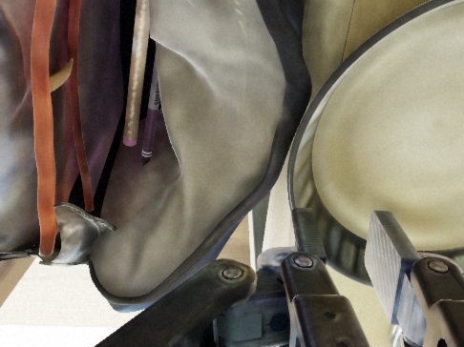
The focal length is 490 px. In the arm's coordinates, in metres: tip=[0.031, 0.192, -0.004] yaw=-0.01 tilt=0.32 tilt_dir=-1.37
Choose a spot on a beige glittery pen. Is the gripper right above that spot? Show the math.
Beige glittery pen: at (140, 21)
Spot straight below the gripper: (309, 120)
Error right in the picture: about -0.095 m
Error up in the picture: about 0.008 m
Picture right, in the arm's axes = (cos(yaw), sin(yaw)) = (cos(-0.01), sin(-0.01)) = (1.000, -0.010)
Picture up, in the arm's axes = (-sin(yaw), cos(yaw)) = (0.010, 1.000)
Move = error right * picture right + error up * picture up = -0.095 * (1.000, -0.010) + 0.008 * (0.010, 1.000) = (-0.095, 0.009) m
Goal = tip + move = (0.031, 0.192) + (-0.095, 0.009) = (-0.064, 0.201) m
Length of the move = sqrt((-0.095)^2 + 0.009^2) = 0.095 m
Lined up (within 0.02 m)? 0.095 >= 0.02, so no
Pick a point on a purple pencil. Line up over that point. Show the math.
Purple pencil: at (145, 151)
Spot straight below the gripper: (309, 120)
Error right in the picture: about -0.103 m
Error up in the picture: about -0.093 m
Picture right, in the arm's axes = (cos(yaw), sin(yaw)) = (cos(-0.01), sin(-0.01)) = (1.000, -0.010)
Picture up, in the arm's axes = (-sin(yaw), cos(yaw)) = (0.010, 1.000)
Move = error right * picture right + error up * picture up = -0.103 * (1.000, -0.010) + (-0.093) * (0.010, 1.000) = (-0.104, -0.092) m
Goal = tip + move = (0.031, 0.192) + (-0.104, -0.092) = (-0.073, 0.100) m
Length of the move = sqrt((-0.104)^2 + (-0.092)^2) = 0.139 m
Already lined up (within 0.02 m)? 0.139 >= 0.02, so no
